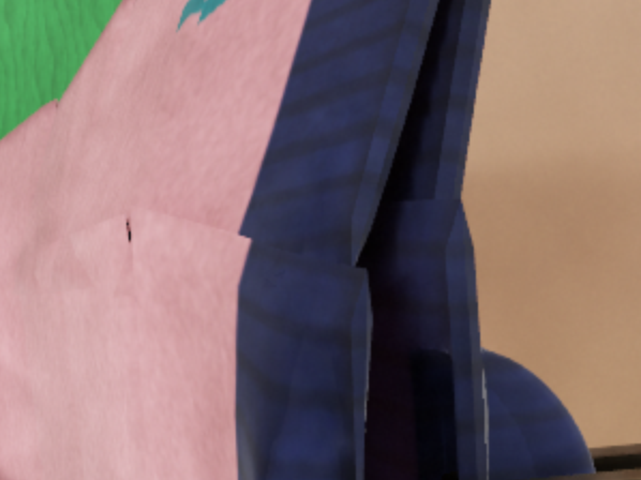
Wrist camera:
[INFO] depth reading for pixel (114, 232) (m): 0.248
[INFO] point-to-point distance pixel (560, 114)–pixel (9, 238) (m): 0.335
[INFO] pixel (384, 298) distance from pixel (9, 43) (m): 0.367
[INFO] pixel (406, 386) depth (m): 0.175
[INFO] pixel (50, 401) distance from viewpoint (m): 0.365
